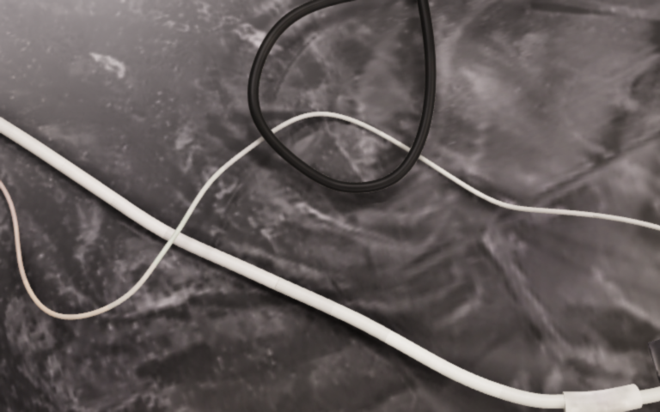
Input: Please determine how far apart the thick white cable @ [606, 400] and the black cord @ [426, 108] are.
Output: approximately 0.196 meters
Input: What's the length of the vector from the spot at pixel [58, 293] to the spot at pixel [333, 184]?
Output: approximately 0.174 meters
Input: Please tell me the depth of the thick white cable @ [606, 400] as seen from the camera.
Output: approximately 0.825 meters
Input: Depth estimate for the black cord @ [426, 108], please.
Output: approximately 0.870 meters
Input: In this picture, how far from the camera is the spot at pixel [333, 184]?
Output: approximately 0.861 meters
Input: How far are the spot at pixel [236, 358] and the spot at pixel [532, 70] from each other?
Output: approximately 0.244 meters
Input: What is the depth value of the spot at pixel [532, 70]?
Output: approximately 0.884 meters
